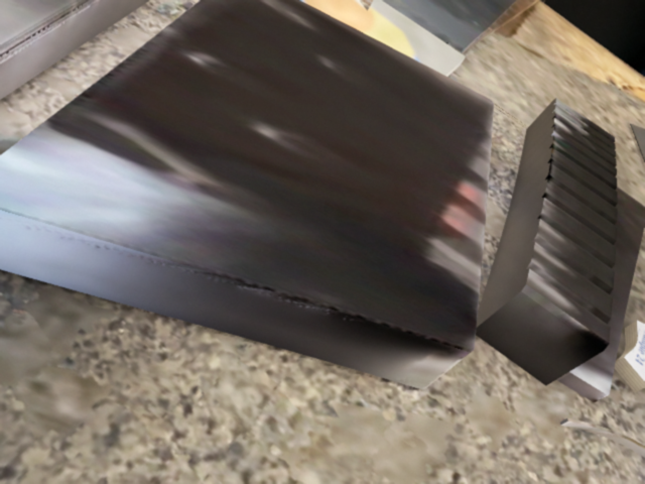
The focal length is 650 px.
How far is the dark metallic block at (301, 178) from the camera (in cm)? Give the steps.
True span ≈ 24.3 cm
Edge pixels: (59, 109), (484, 230)
Span in pixels = √((484 − 59)² + (230 − 109)²) = 442 px
Depth = focal length × true span ÷ span in pixels = 650 × 24.3 ÷ 442 = 35.7 cm
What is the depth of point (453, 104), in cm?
45.3
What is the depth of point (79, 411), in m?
0.298
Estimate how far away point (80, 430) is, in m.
0.294
